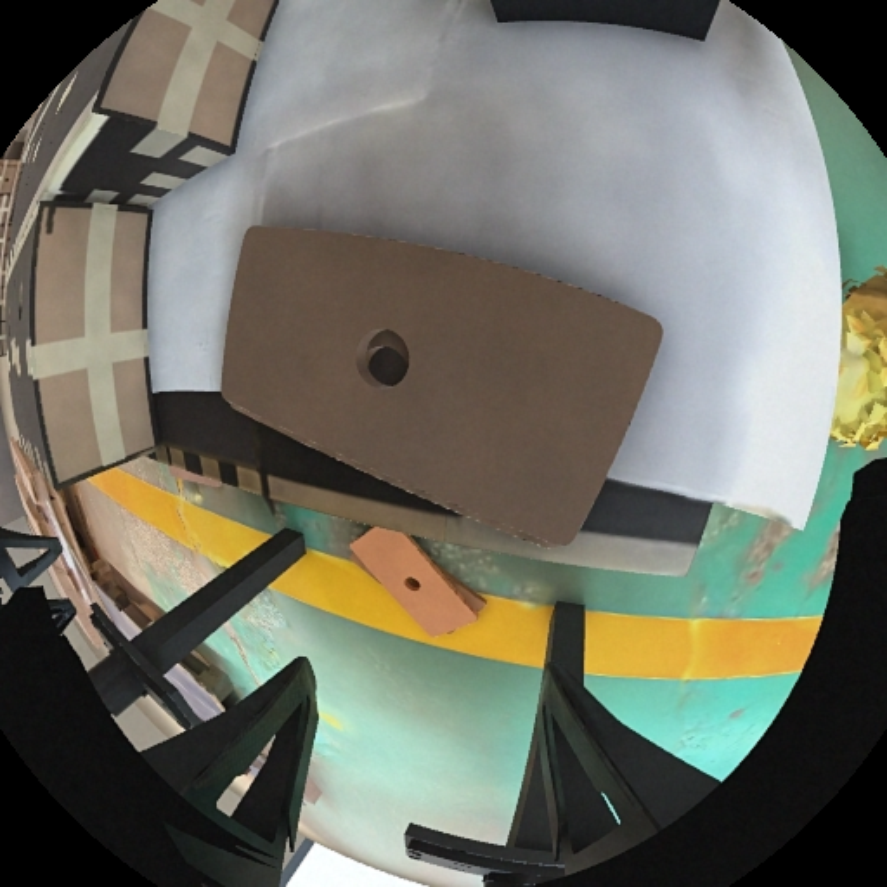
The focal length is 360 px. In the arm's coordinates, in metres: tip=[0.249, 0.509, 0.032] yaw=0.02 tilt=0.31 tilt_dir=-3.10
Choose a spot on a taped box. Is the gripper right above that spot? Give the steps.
Taped box: pixel (200, 111)
Where the gripper would land: (490, 531)
Error right in the image ≈ -0.168 m
Error up in the image ≈ 0.254 m
Image right, in the arm's axes = (cos(yaw), sin(yaw)) = (cos(0.02), sin(0.02)) = (1.000, 0.020)
Image up, in the arm's axes = (-sin(yaw), cos(yaw)) = (-0.020, 1.000)
Move = error right × image right + error up × image up = -0.168 × (1.000, 0.020) + 0.254 × (-0.020, 1.000) = (-0.173, 0.251) m
Goal = tip + move = (0.249, 0.509) + (-0.173, 0.251) = (0.076, 0.760) m
Length of the move = √((-0.173)² + 0.251²) = 0.305 m
Lined up (within 0.02 m)? 0.305 ≥ 0.02, so no
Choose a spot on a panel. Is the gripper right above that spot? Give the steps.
Panel: pixel (515, 453)
Where the gripper would land: (490, 531)
Error right in the image ≈ 0.012 m
Error up in the image ≈ 0.049 m
Image right, in the arm's axes = (cos(yaw), sin(yaw)) = (cos(0.02), sin(0.02)) = (1.000, 0.020)
Image up, in the arm's axes = (-sin(yaw), cos(yaw)) = (-0.020, 1.000)
Move = error right × image right + error up × image up = 0.012 × (1.000, 0.020) + 0.049 × (-0.020, 1.000) = (0.011, 0.049) m
Goal = tip + move = (0.249, 0.509) + (0.011, 0.049) = (0.260, 0.558) m
Length of the move = √(0.011² + 0.049²) = 0.050 m
Lined up (within 0.02 m)? 0.050 ≥ 0.02, so no
